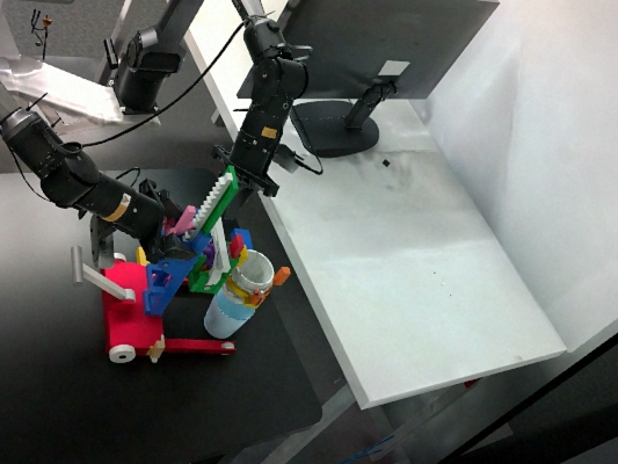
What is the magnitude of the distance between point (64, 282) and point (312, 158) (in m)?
0.650

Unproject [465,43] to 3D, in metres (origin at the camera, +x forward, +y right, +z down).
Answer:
(1.838, 0.358, -0.430)

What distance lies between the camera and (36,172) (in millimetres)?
1073

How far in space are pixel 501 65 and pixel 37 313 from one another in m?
1.180

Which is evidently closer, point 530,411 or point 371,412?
point 371,412

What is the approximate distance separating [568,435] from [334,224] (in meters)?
1.488

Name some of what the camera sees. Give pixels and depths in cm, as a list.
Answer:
- white arched bracket (222, 261): 125.8 cm
- mast (182, 268): 127.6 cm
- leg (182, 345): 138.3 cm
- pink lever (184, 223): 122.0 cm

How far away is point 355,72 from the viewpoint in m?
1.742

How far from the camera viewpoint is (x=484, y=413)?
2.035m

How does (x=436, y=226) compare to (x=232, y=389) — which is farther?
(x=436, y=226)

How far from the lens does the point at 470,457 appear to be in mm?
2462

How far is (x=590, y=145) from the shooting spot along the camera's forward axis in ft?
5.658

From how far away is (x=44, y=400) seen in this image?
4.064 feet

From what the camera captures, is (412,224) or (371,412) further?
(371,412)

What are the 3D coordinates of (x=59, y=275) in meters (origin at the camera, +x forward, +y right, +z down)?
(1.385, -0.424, 0.074)

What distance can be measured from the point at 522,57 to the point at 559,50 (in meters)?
0.099

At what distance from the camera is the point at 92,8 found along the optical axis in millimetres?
2921

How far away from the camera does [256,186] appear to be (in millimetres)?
1211
